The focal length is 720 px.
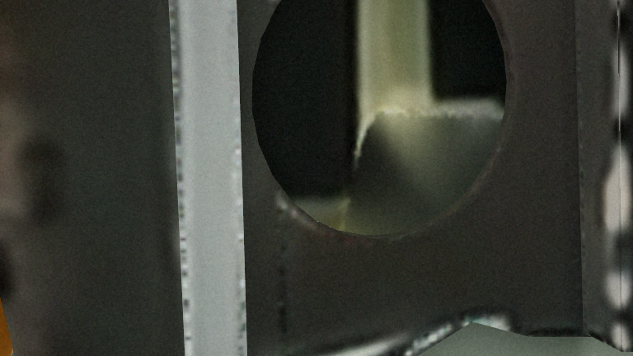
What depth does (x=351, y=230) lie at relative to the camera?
10.8 centimetres

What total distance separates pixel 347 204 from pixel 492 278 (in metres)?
0.02

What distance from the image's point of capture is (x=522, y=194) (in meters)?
0.10

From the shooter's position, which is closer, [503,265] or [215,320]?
[215,320]

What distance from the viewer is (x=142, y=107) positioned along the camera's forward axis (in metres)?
0.08

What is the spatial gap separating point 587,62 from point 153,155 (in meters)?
0.06

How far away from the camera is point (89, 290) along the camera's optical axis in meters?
0.08

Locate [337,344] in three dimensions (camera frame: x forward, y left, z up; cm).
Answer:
(9.5, -0.3, -2.2)

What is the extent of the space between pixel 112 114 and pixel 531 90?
0.186 feet

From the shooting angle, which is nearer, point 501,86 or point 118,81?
point 118,81

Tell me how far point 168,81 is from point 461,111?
0.160 feet

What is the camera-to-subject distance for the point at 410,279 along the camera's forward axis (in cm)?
9.7

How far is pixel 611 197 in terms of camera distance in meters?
0.10

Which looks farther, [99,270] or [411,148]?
[411,148]

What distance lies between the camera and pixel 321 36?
0.333ft

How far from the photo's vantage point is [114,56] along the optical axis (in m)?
0.08

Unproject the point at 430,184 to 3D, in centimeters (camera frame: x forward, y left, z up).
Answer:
(11.1, -1.8, -0.1)

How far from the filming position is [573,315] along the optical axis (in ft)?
0.36

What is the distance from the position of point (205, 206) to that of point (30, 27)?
0.086ft

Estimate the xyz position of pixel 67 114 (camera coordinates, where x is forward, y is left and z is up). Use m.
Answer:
(0.078, 0.027, 0.007)
